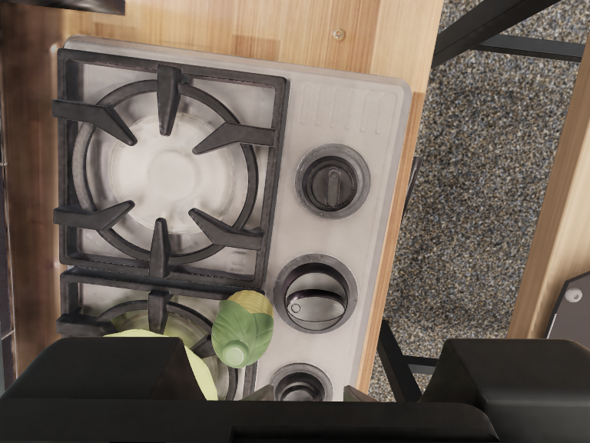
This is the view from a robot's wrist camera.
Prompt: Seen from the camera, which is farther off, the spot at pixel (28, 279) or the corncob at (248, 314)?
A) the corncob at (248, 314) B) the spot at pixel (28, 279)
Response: B

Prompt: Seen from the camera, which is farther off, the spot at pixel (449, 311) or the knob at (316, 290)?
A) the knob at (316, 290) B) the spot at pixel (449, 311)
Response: B

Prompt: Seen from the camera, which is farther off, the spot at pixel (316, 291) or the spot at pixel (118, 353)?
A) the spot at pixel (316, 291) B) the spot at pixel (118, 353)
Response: A

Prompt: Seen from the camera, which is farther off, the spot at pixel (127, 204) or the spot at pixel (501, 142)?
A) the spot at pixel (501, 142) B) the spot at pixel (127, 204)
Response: A

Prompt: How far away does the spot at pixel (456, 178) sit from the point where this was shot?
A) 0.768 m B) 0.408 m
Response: A

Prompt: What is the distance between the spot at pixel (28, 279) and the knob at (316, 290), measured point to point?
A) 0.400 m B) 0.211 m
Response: B

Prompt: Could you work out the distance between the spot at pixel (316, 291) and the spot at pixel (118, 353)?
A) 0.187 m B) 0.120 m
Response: A

